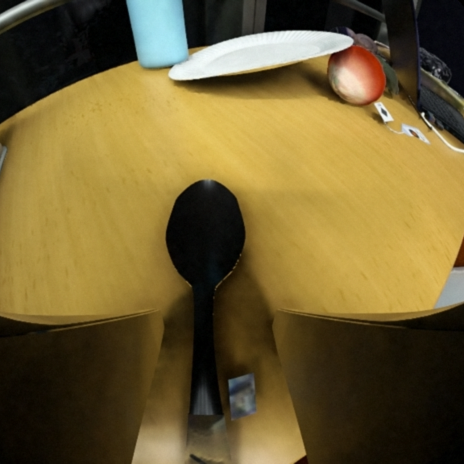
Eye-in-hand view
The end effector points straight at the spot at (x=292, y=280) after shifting 3.6 centimeters to the right and 0.4 centimeters up.
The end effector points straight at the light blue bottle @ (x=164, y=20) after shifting 6.1 centimeters to the left and 21.1 centimeters up.
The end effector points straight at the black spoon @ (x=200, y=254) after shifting 0.8 centimeters to the left and 1.3 centimeters up.
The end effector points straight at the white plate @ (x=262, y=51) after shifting 6.0 centimeters to the right and 17.6 centimeters up.
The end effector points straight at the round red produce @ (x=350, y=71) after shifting 13.8 centimeters to the right and 14.4 centimeters up.
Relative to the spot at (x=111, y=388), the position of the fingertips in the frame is higher.
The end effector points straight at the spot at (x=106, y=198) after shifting 6.9 centimeters to the left and 3.1 centimeters up.
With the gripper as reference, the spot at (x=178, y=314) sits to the left.
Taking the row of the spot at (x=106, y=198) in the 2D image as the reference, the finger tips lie below it.
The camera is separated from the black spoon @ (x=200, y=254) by 11.0 centimeters.
